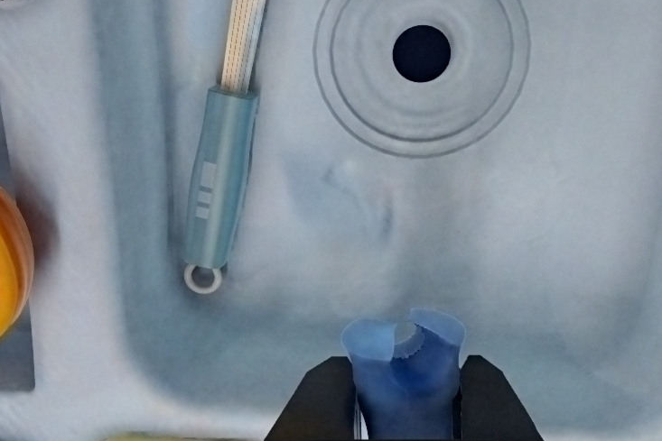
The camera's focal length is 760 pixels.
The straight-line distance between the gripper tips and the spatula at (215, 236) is eleven centimetres.
